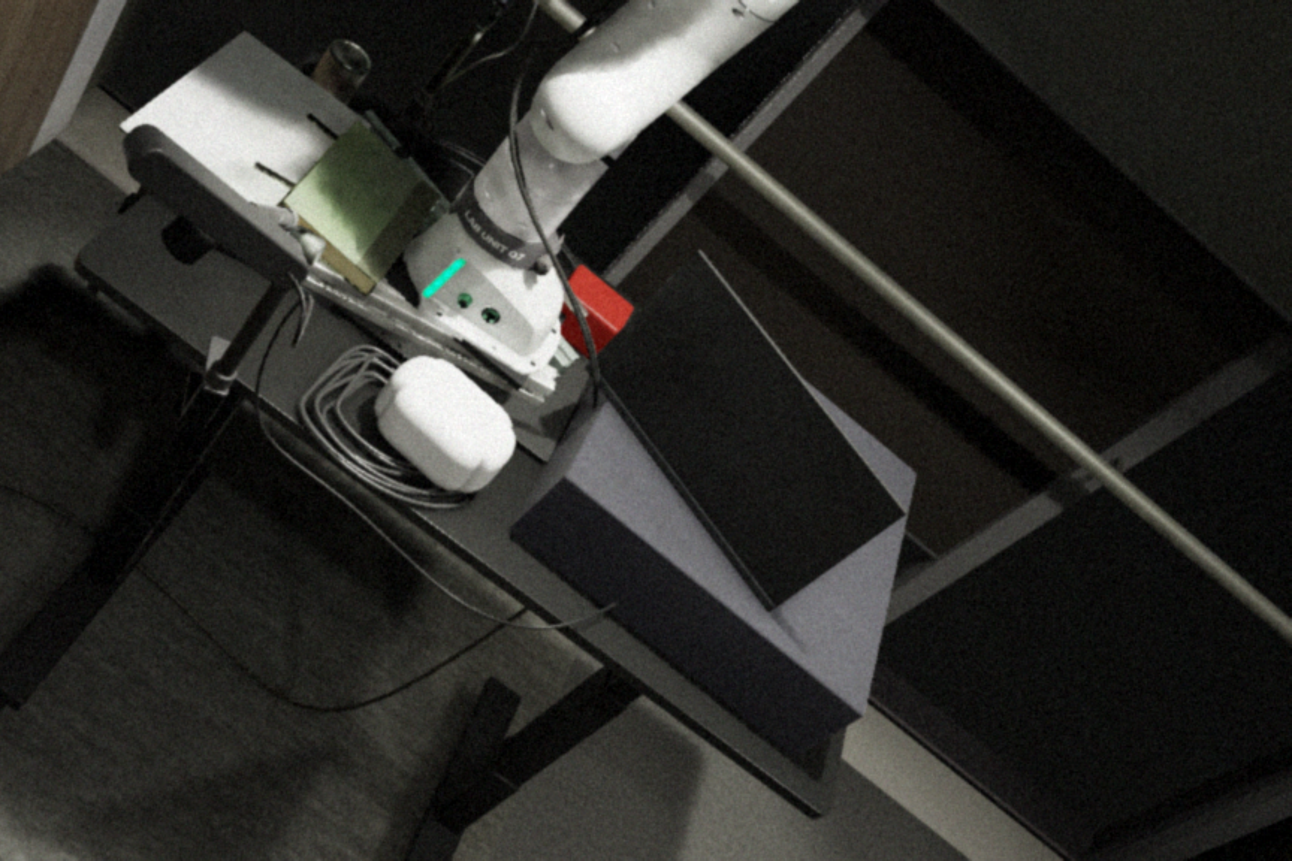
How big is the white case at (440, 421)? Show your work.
True size: about 15.7 cm
Edge pixels: (390, 376), (497, 472)
Size in pixels = sqrt((497 - 390)^2 + (472 - 376)^2) = 144 px
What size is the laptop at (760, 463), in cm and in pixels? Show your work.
True size: about 35.4 cm
Edge pixels: (640, 310), (838, 563)
Size in pixels = sqrt((838 - 640)^2 + (563 - 310)^2) = 321 px
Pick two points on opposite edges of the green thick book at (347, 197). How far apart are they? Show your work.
True size: about 14.2 cm
Edge pixels: (313, 166), (403, 248)
Size in pixels = sqrt((403 - 313)^2 + (248 - 166)^2) = 122 px
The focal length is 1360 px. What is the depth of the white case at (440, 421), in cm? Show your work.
Distance from the camera = focal length * true size / size in pixels = 1360 * 15.7 / 144 = 148.3 cm
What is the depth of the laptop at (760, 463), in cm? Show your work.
Distance from the camera = focal length * true size / size in pixels = 1360 * 35.4 / 321 = 150.0 cm
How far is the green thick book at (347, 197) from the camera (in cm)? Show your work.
Distance from the camera = focal length * true size / size in pixels = 1360 * 14.2 / 122 = 158.3 cm
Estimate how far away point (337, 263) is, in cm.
156.5
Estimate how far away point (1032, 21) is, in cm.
213.7
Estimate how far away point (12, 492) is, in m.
2.306
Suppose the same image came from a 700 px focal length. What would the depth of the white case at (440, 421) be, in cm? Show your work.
Distance from the camera = focal length * true size / size in pixels = 700 * 15.7 / 144 = 76.3 cm
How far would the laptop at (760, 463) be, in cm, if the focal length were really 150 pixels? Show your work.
Distance from the camera = focal length * true size / size in pixels = 150 * 35.4 / 321 = 16.5 cm
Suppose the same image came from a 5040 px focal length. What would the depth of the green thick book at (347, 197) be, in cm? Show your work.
Distance from the camera = focal length * true size / size in pixels = 5040 * 14.2 / 122 = 586.6 cm
